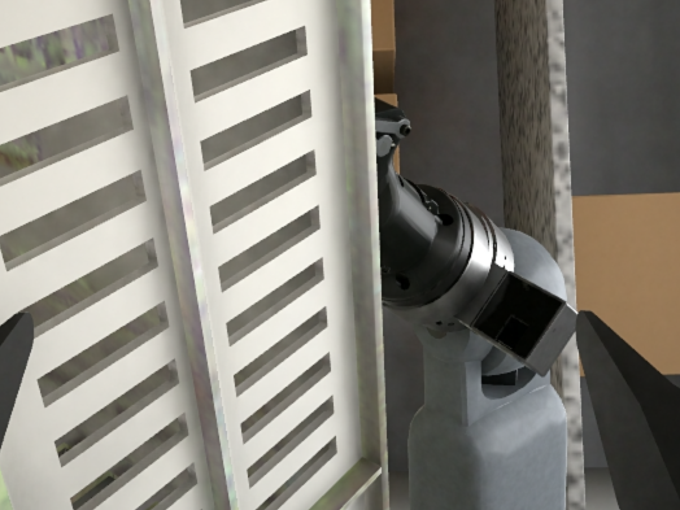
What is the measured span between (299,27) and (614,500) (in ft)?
5.15

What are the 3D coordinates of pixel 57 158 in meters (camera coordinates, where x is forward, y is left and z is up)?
(0.206, 0.067, 0.023)

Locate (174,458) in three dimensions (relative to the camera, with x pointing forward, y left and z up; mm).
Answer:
(269, 51, -63)

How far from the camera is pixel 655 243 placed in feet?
5.05

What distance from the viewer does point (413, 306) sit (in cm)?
47.5

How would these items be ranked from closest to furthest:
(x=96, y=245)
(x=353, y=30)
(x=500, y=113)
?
(x=96, y=245), (x=353, y=30), (x=500, y=113)

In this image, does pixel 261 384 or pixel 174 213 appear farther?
pixel 261 384

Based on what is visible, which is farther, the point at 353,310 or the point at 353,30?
the point at 353,310

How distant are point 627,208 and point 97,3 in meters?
1.46

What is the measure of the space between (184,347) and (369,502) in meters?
0.15

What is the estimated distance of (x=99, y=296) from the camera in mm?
229

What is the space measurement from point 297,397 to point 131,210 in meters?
0.12

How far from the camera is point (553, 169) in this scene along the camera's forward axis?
1450 millimetres

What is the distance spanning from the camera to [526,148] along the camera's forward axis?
1700 mm

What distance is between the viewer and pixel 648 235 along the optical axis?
1540 mm

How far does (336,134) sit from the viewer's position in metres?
0.29

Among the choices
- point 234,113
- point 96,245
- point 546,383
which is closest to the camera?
point 96,245

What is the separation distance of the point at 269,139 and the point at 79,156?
0.07 m

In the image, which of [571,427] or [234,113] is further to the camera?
[571,427]

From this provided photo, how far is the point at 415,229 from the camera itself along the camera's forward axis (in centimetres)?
44.3

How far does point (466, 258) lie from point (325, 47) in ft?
0.71

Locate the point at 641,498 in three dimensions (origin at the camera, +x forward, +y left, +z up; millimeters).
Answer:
(130, -45, -36)

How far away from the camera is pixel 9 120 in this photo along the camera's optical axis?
0.19 metres
